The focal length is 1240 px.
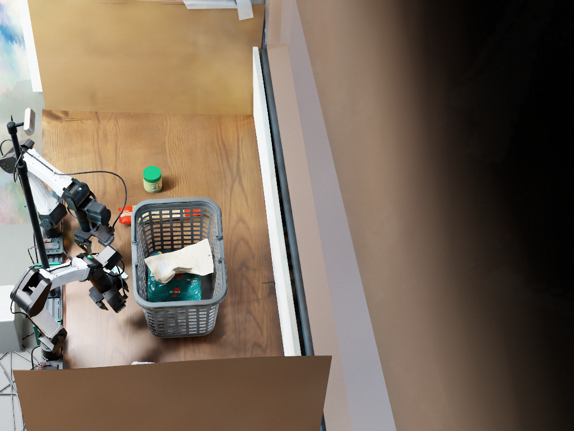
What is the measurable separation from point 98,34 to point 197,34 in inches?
13.93

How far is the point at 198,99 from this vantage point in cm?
475.0

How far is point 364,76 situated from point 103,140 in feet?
7.625

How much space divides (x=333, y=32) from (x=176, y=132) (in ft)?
6.458

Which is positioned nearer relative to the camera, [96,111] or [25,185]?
[25,185]

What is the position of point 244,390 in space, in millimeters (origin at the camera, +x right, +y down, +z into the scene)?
(-116, 474, 3371)

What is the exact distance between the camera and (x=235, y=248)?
14.577ft

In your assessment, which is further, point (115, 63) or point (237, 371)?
point (115, 63)

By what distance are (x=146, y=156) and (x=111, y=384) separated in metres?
1.552

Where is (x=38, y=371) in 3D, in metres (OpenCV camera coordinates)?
(-0.642, 0.403, 3.206)

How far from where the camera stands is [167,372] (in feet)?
10.724

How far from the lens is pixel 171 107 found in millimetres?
4788

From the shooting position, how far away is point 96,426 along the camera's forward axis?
343.2cm

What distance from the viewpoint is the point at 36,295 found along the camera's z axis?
12.303 feet

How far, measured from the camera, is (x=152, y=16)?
438.4cm

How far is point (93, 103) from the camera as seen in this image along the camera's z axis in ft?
15.642

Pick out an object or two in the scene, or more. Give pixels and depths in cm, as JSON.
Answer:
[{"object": "grey plastic basket", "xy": [161, 321], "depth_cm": 420.9}, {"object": "cream bag", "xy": [201, 264], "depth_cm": 420.9}]

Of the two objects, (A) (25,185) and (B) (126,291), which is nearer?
(A) (25,185)
